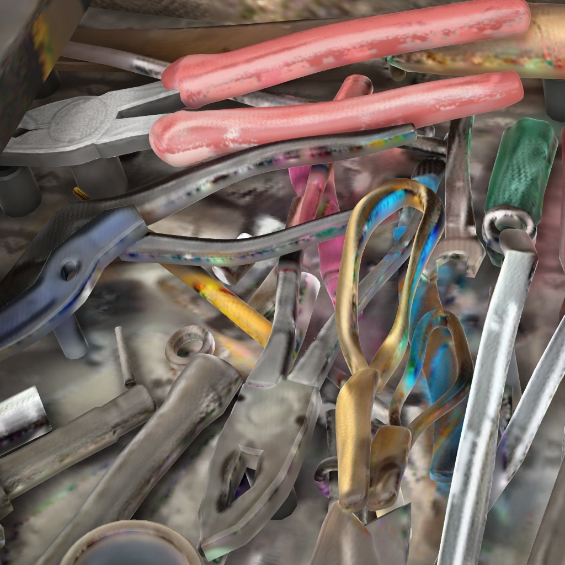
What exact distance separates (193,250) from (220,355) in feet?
0.147

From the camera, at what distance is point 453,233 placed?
64.8 cm

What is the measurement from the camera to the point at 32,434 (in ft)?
2.127

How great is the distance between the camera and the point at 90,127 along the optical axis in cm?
70.1

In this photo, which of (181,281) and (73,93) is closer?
(181,281)

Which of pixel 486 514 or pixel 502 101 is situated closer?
pixel 486 514

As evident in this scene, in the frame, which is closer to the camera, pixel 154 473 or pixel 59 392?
pixel 154 473

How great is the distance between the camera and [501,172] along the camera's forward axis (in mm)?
675

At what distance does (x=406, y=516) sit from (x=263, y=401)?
0.246ft

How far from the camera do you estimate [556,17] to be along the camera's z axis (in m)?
0.678

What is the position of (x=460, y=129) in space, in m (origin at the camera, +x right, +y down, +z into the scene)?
(0.068, -0.058, 0.678)

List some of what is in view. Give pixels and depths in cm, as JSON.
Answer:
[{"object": "red handled pliers", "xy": [138, 128], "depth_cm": 69.3}, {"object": "bare metal pliers", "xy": [260, 444], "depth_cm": 59.1}, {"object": "blue pliers", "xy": [24, 291], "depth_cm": 66.7}, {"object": "green screwdriver", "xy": [516, 167], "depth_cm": 67.3}, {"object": "silver wrench", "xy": [502, 319], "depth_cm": 59.7}, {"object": "long box spanner", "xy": [122, 498], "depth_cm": 61.4}]

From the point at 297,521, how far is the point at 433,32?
195 millimetres

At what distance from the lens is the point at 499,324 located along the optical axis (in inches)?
23.48

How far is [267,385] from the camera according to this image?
0.608 metres

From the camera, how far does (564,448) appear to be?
59.5 centimetres

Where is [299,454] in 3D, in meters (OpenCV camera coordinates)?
(0.006, 0.057, 0.592)

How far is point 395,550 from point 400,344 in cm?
7.2
